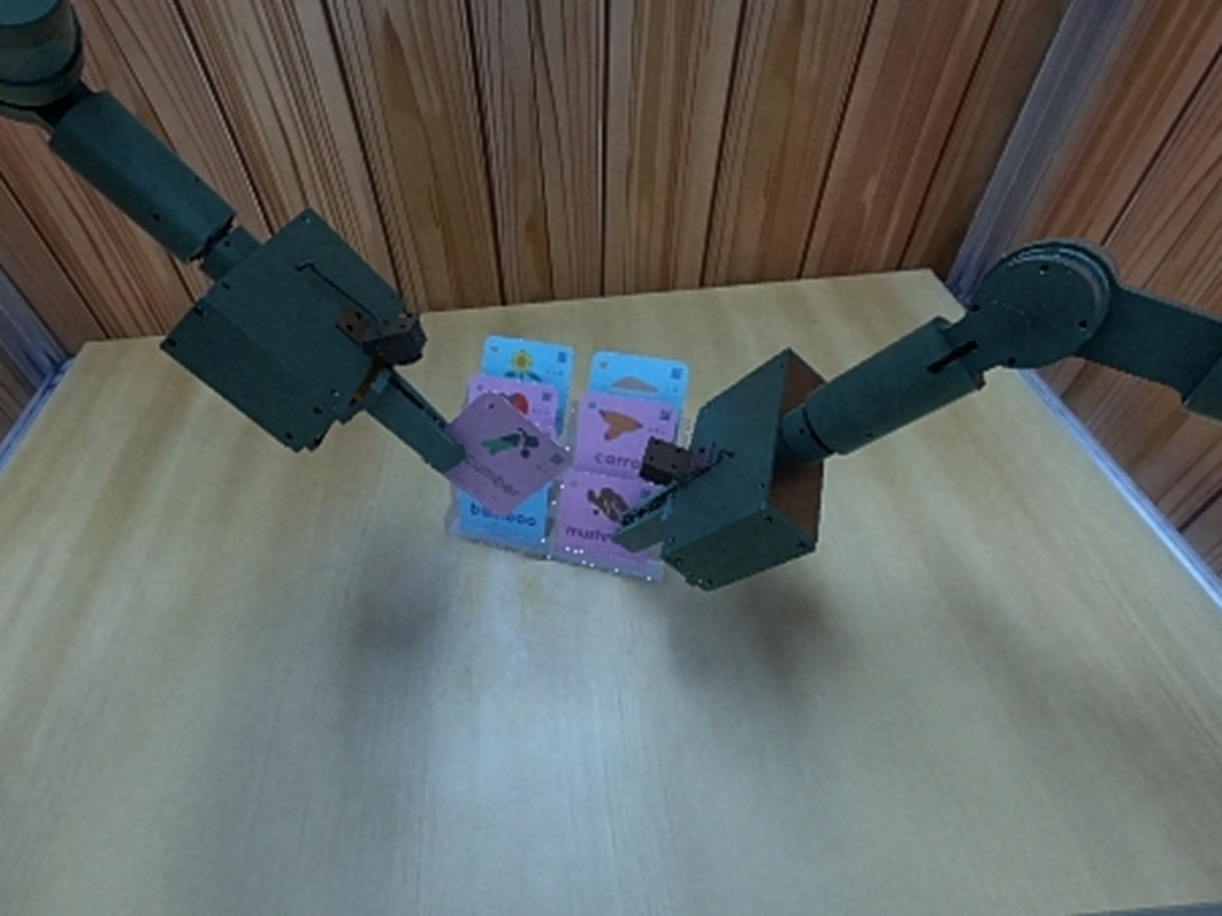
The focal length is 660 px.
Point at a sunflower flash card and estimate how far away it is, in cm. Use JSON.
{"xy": [529, 367], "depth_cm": 57.3}
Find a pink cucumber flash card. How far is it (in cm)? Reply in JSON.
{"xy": [491, 459], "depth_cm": 46.2}
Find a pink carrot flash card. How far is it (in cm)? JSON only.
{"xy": [616, 448], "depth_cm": 55.7}
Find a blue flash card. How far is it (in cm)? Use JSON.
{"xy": [646, 375], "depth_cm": 54.8}
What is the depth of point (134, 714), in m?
0.514
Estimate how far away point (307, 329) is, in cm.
37.0
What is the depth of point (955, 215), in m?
0.809
